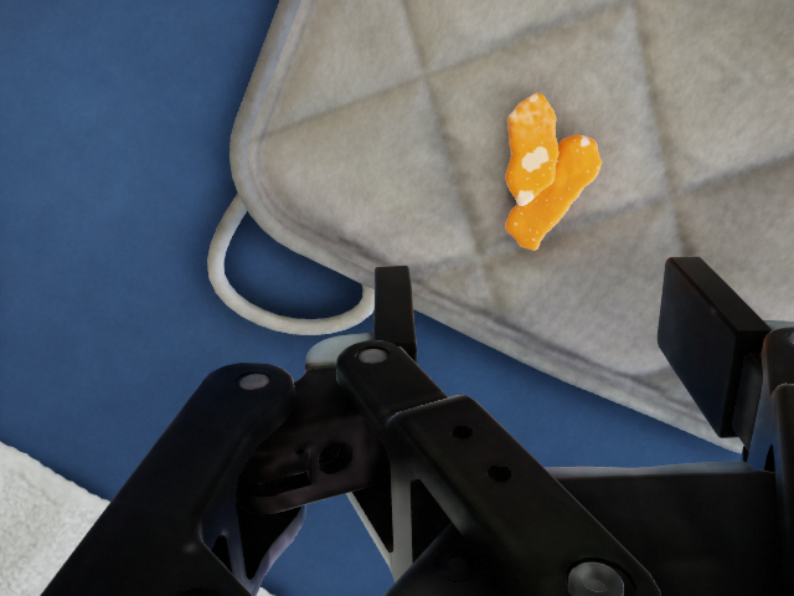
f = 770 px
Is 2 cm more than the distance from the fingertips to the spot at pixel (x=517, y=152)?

no

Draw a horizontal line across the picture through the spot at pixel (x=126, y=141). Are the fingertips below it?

Yes.

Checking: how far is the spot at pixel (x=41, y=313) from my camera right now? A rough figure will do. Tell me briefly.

Depth: 24 cm.

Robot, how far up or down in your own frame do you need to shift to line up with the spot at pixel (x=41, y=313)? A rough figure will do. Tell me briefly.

Estimate: 3 cm down.

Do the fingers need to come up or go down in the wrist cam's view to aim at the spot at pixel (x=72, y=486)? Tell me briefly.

Direction: down.

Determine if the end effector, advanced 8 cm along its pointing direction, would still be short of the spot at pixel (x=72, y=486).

no

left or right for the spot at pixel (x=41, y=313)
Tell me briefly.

Left, judging by the image.

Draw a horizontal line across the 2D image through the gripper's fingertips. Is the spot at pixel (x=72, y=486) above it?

No.

